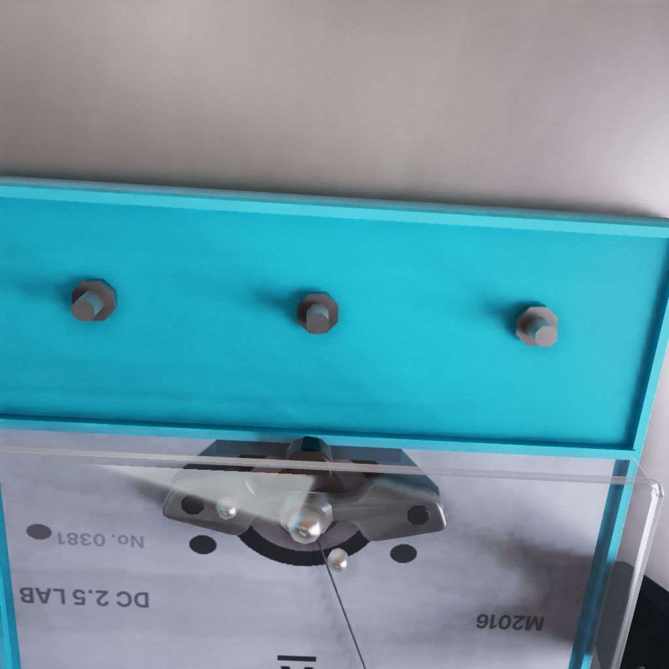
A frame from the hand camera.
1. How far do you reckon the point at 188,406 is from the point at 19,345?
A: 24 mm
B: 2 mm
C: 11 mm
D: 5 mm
A
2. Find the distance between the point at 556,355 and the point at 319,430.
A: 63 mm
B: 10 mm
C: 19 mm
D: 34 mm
D
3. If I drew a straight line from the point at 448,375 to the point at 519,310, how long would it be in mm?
13 mm.
